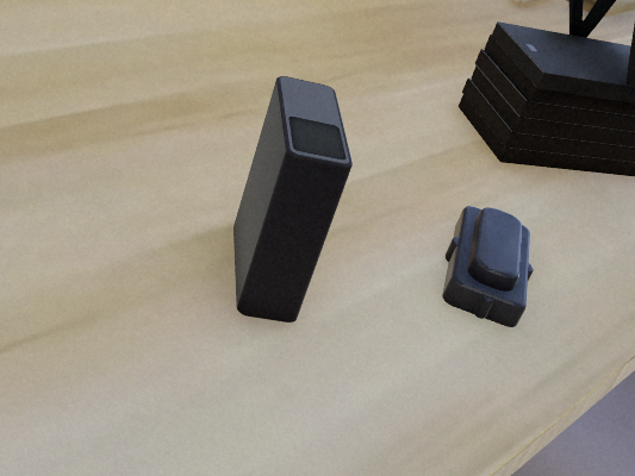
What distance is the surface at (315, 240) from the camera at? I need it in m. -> 0.483 metres from the camera.
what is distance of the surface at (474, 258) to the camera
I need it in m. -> About 0.577 metres.
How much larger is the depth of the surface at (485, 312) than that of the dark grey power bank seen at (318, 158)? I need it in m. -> Around 0.112 metres, I think.
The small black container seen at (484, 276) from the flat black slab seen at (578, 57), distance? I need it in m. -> About 0.271 metres, straight-line.
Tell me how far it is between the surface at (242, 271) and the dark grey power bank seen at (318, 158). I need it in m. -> Roughly 0.090 metres in a straight line.
